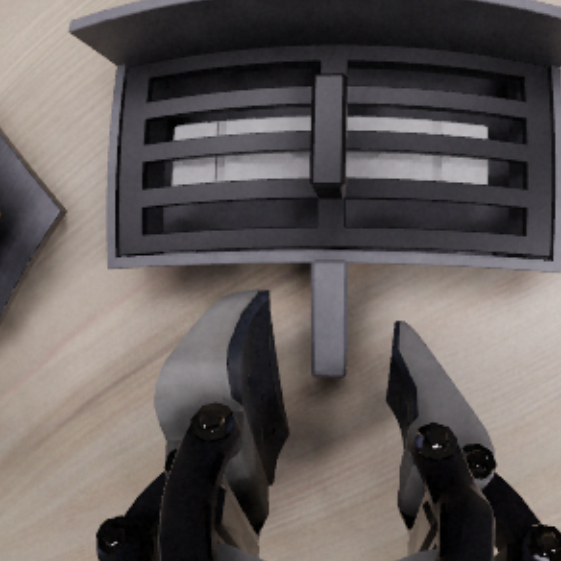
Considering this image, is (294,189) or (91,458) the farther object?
(91,458)

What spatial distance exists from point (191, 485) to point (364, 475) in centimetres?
10.2

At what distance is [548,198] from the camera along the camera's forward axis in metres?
0.108

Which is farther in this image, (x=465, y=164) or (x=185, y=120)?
(x=185, y=120)

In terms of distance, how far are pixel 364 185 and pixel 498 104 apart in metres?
0.048

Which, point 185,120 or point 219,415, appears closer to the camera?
point 219,415

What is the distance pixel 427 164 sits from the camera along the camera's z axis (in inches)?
4.63

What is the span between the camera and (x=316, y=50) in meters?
0.116

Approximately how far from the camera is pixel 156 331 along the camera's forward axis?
0.157m

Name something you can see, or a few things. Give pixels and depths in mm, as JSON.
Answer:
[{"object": "dark grey slotted tray", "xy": [535, 91], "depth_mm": 106}, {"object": "light grey block", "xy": [435, 164], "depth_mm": 119}]

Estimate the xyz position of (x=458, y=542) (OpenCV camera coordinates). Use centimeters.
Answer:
(2.7, 4.1, 5.3)

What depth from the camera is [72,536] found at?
0.576 feet

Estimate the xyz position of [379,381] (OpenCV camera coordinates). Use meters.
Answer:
(0.035, 0.035, 0.145)

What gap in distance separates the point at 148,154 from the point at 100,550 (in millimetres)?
107

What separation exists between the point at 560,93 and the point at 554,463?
0.463 feet

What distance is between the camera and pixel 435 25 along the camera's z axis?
0.097 metres

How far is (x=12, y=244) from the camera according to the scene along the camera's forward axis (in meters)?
0.159

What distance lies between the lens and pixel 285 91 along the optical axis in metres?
0.118
